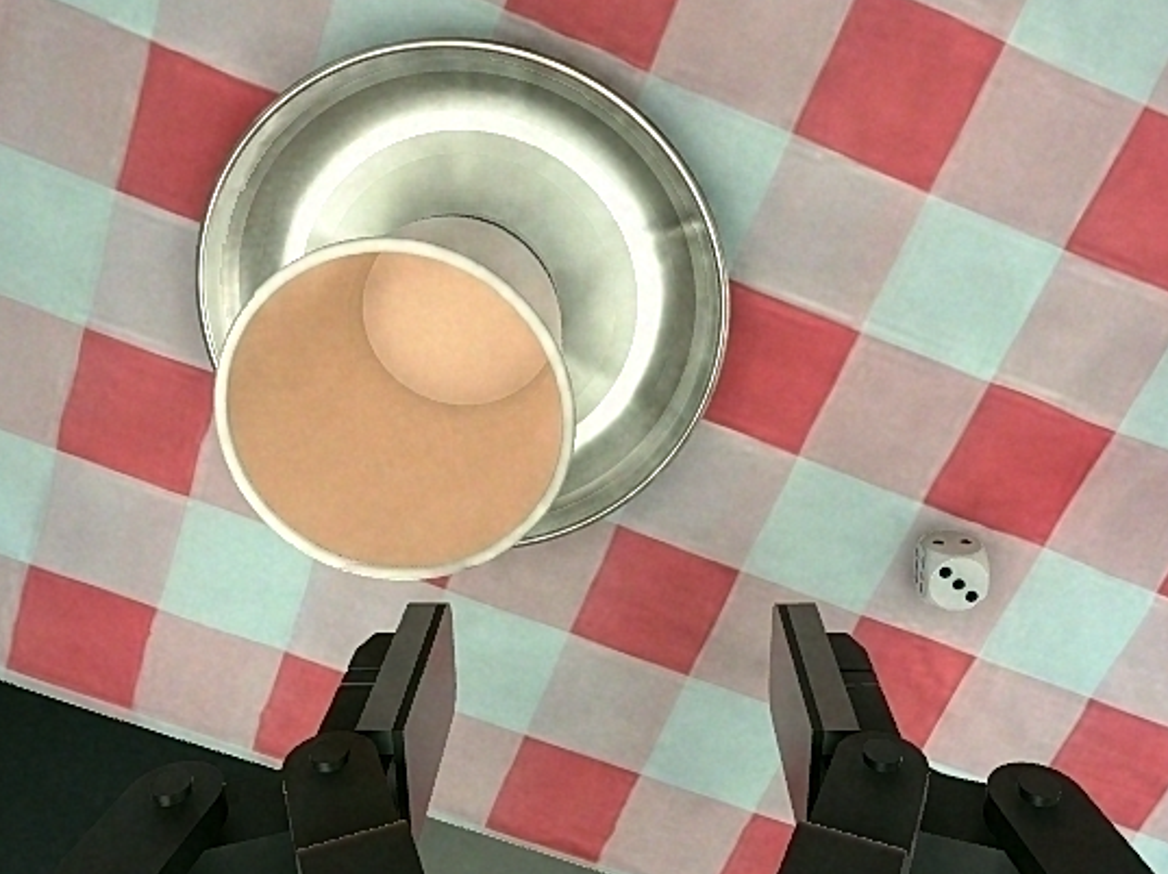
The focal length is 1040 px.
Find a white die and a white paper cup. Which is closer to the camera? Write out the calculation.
White die: at (953, 555), depth ≈ 29.3 cm
White paper cup: at (431, 453), depth ≈ 26.2 cm
Comparison: 26.2 < 29.3
Answer: white paper cup
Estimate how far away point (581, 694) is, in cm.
33.0
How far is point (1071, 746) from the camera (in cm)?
33.4
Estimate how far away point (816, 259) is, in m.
0.284
